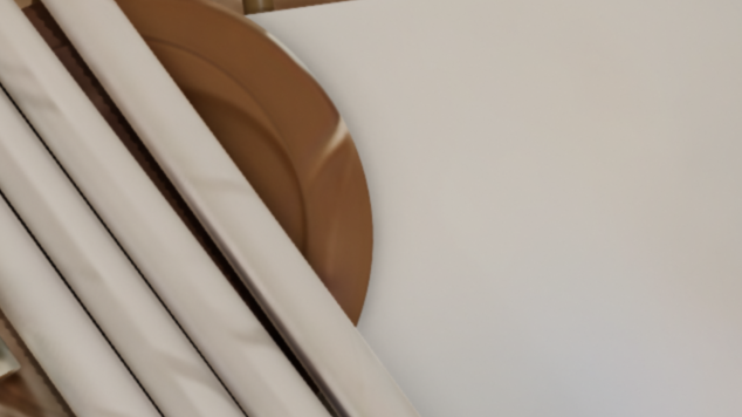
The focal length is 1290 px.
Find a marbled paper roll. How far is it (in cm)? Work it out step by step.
Location: (102, 400)
Opposite edges: (14, 327), (68, 288)
Size in pixels = √((68 − 14)² + (327 − 288)²) = 67 px
Real size ≈ 3.9 cm
Depth = focal length × real size / size in pixels = 1290 × 3.9 / 67 = 75.1 cm
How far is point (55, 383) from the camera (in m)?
0.739
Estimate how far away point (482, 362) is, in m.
0.774
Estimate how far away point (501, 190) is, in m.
0.803
